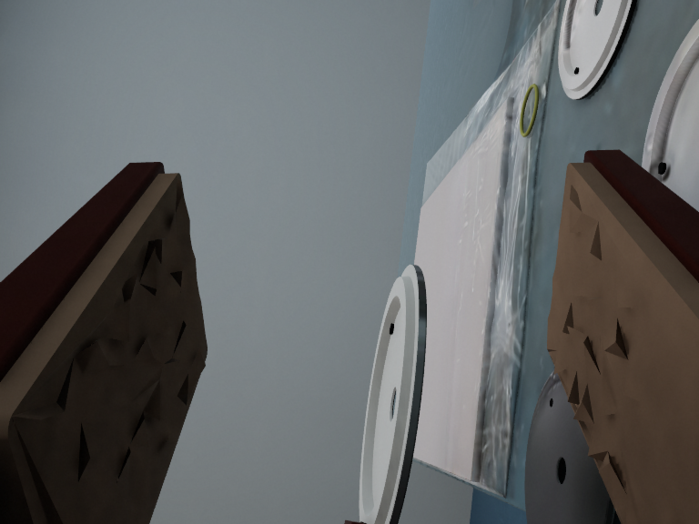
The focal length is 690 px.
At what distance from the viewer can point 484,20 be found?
25.42 inches

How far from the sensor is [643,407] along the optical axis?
0.050 meters

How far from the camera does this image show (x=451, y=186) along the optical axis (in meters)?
0.649

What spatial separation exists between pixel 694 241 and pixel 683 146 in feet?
0.661

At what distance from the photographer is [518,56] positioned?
1.614ft

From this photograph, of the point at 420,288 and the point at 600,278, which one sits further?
the point at 420,288

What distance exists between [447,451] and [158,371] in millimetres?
475

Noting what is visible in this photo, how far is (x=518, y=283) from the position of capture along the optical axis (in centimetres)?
41.1

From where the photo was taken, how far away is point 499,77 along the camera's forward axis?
543 millimetres

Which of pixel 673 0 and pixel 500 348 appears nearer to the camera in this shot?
pixel 673 0

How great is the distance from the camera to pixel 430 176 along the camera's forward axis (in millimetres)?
825

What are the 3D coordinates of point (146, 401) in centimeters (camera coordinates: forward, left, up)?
(5.7, 1.7, -1.2)

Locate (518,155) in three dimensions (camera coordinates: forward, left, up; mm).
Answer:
(451, -111, 70)

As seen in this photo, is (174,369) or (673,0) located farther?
(673,0)

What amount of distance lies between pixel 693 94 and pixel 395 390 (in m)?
0.139

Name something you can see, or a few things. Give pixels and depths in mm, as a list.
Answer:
- yellow-green rubber band (536, 87): 425 mm
- round white cap (581, 28): 364 mm
- flat white rectangular sheet (462, 344): 508 mm

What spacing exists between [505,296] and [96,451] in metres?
0.405

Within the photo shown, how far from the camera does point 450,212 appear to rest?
0.639 m
